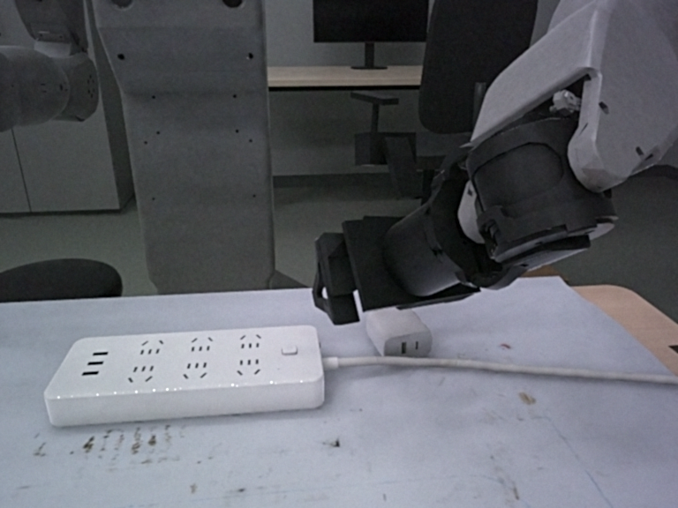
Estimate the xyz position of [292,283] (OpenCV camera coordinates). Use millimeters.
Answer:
(-102, 65, 1206)

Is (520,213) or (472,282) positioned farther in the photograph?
(472,282)

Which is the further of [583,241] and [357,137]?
[357,137]

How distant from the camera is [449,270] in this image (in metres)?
0.341

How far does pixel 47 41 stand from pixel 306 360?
2.403 ft

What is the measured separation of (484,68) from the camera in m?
2.032

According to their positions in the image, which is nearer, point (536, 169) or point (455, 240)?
point (536, 169)

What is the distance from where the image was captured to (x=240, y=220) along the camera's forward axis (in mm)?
771

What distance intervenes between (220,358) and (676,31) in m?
0.413

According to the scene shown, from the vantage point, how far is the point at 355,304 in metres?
0.398

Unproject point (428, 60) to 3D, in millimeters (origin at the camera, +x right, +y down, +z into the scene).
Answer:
(313, -676, 1908)

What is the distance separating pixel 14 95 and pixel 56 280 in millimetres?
659

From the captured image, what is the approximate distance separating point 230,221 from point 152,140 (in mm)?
148

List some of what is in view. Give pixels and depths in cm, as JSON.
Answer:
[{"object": "white power strip", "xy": [80, 392], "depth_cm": 41.2}]

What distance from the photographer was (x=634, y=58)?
310 mm

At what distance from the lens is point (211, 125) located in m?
0.716

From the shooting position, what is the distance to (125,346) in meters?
0.471

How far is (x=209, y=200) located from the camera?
755 millimetres
